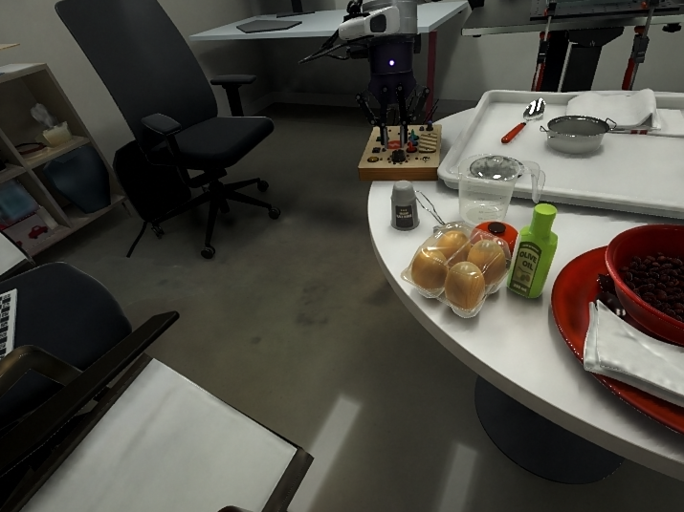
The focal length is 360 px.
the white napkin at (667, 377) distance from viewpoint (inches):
12
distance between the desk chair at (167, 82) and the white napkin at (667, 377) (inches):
79
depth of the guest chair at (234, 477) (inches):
25
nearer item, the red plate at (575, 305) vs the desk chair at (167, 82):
red plate
